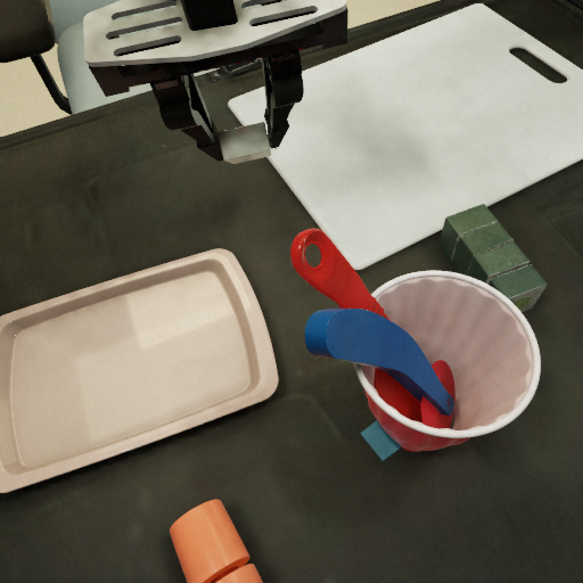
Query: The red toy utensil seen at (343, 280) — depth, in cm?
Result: I'd estimate 25.8 cm.
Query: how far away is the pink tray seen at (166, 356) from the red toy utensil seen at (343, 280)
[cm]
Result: Roughly 19.4 cm.
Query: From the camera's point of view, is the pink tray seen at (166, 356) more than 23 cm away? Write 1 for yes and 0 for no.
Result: 1
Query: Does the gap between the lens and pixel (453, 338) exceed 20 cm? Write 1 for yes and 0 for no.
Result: 1
